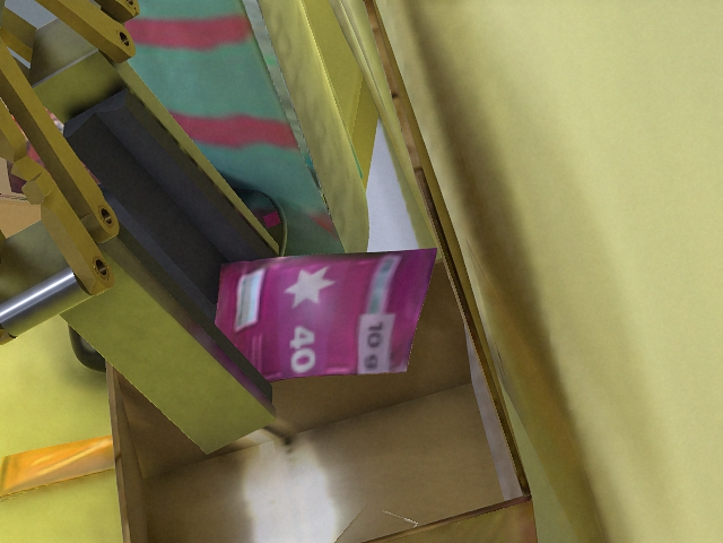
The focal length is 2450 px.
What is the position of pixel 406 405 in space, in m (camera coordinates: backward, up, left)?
(-0.725, -0.040, -0.013)

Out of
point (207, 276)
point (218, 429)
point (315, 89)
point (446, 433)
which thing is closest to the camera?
point (218, 429)

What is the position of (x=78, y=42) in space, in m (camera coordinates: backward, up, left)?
(-0.625, 0.058, 0.072)

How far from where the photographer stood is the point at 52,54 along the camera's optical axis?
2.063 feet

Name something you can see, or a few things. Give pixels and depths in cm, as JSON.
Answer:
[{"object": "magenta packet", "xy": [347, 335], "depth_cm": 62.7}, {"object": "small orange block", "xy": [15, 472], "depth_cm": 74.7}]

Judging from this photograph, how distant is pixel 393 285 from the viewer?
2.089 ft

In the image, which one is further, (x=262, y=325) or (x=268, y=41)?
(x=268, y=41)

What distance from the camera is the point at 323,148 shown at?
2.490 ft

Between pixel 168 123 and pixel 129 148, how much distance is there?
0.040ft

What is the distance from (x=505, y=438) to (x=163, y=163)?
0.375 feet

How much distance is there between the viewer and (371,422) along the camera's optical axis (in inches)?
28.46

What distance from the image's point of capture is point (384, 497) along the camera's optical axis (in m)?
0.696

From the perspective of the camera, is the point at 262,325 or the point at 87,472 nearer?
the point at 262,325

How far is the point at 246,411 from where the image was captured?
24.04 inches

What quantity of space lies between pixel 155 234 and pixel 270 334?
0.042m

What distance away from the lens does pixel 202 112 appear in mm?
734

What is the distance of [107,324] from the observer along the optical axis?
1.927ft

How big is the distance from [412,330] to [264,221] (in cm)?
12.5
